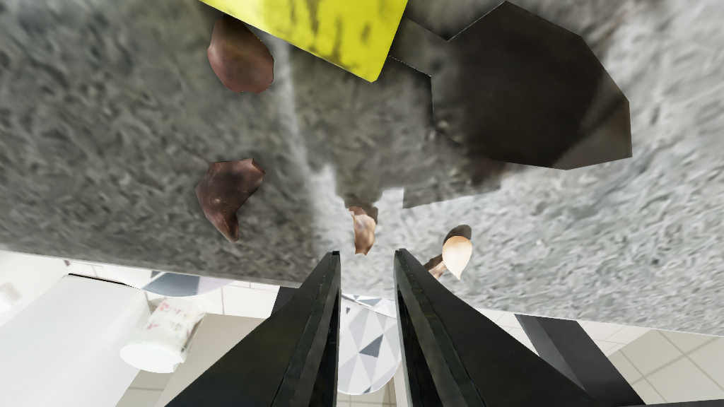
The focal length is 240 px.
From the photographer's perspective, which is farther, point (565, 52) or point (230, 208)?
point (230, 208)

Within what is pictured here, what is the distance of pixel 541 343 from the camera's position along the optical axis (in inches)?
14.82

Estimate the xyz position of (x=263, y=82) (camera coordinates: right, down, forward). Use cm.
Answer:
(-3.6, -4.4, 8.5)

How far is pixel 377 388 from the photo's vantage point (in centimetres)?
66.0

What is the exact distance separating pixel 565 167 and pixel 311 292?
4.71 inches

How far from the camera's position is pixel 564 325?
0.368 meters

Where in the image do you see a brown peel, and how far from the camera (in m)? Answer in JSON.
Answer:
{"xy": [362, 237], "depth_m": 0.122}

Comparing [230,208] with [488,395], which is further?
[230,208]

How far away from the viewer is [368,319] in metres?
0.703

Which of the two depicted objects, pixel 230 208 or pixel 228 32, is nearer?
pixel 228 32

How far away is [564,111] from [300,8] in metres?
0.100

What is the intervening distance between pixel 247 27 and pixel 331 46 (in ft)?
0.110

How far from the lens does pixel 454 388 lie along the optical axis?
3.8 centimetres

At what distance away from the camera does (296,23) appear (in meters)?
0.064

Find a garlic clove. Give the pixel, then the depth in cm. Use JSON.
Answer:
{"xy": [459, 249], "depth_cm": 11.8}

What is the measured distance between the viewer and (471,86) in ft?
0.277

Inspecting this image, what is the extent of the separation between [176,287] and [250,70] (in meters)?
0.466

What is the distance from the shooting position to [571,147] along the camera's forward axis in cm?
10.0

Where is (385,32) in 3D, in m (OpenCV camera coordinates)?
(0.007, -0.047, 0.065)

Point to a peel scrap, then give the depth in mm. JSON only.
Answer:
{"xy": [232, 193], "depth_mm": 107}
